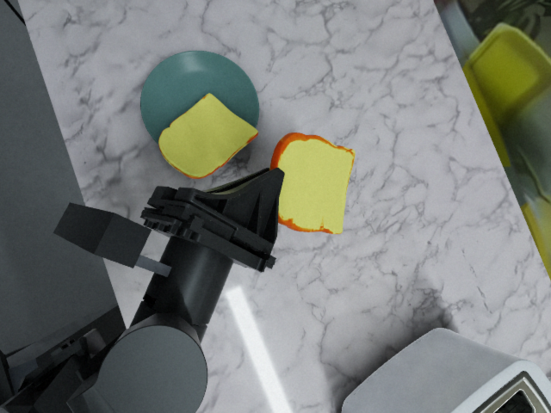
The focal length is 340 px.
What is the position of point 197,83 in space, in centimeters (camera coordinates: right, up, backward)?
(-12.6, 19.9, -54.7)

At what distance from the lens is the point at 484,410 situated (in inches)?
15.74

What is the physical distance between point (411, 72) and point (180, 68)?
415 millimetres

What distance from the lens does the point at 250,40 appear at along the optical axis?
58.2cm

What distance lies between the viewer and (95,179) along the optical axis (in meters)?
0.500

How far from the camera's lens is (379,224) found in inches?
23.17

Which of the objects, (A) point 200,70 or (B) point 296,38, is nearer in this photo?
(A) point 200,70

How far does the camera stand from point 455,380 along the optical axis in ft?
1.419

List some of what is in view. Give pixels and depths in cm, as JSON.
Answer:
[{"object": "toast slice", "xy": [300, 162], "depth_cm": 35.9}]

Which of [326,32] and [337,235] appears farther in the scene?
[326,32]

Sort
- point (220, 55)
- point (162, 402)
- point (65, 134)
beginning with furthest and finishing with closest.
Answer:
1. point (220, 55)
2. point (65, 134)
3. point (162, 402)

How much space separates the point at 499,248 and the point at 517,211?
8.1 centimetres

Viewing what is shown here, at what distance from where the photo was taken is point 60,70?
50.9 centimetres

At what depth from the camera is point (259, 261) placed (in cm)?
28.5

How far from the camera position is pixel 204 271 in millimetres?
258

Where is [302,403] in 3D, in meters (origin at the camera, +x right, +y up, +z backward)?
(0.041, -0.300, -0.523)

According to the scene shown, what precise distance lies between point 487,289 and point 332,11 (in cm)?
56.3

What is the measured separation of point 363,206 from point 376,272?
0.112 meters
